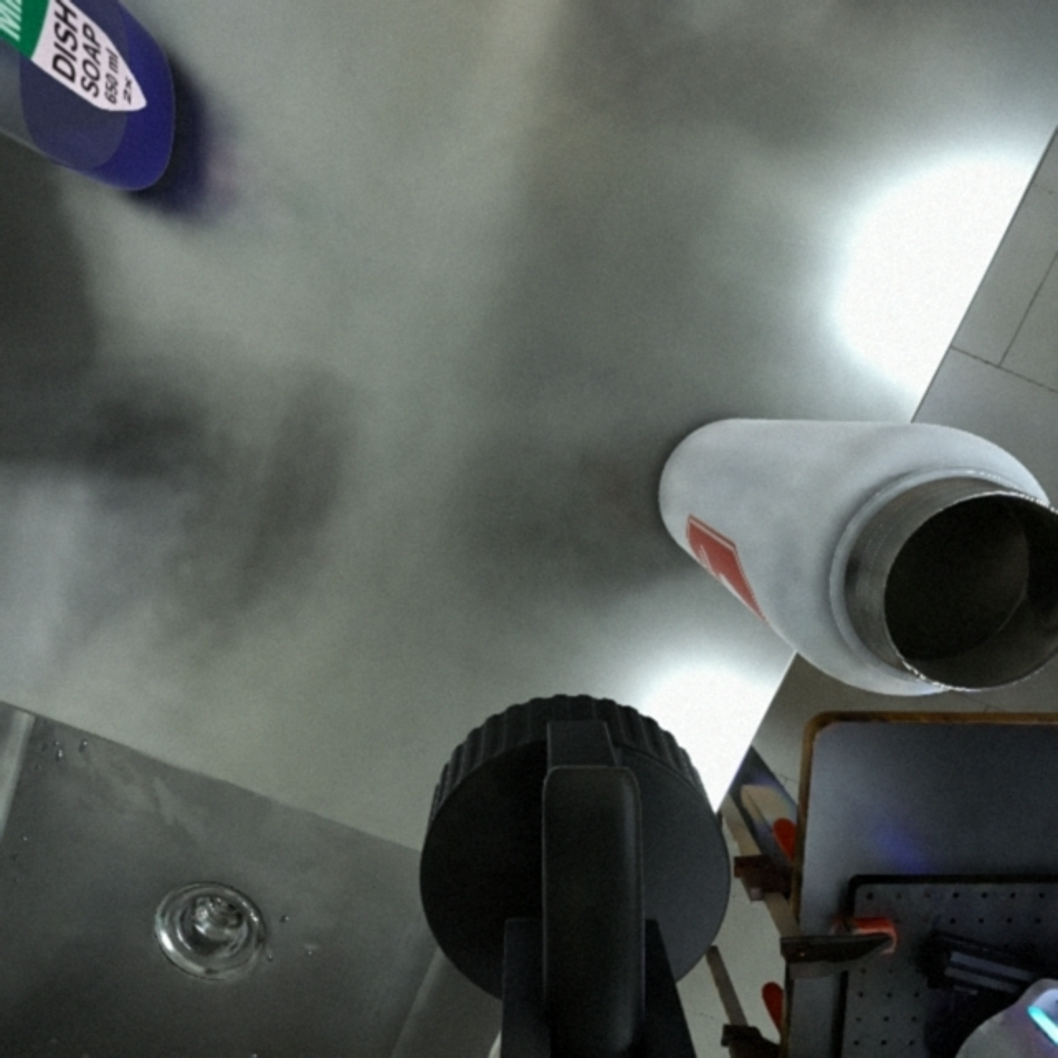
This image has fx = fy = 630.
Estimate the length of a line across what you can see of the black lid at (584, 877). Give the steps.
True span ≈ 7.0 cm
Edges: (436, 784), (705, 953)
Apparent span = √((705 − 436)² + (953 − 784)²) = 318 px
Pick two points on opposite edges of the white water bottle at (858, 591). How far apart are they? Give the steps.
True span ≈ 8.7 cm
Edges: (856, 685), (862, 421)
Apparent span = √((862 − 856)² + (685 − 421)²) = 264 px
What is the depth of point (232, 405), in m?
0.393
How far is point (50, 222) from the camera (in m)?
0.375
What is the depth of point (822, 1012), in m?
0.600
